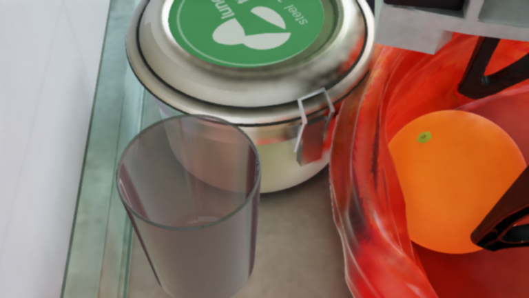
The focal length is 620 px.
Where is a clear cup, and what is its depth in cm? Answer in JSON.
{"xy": [195, 187], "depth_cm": 34.0}
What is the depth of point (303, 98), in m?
0.30
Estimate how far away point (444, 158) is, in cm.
30.1
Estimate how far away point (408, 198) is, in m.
0.31
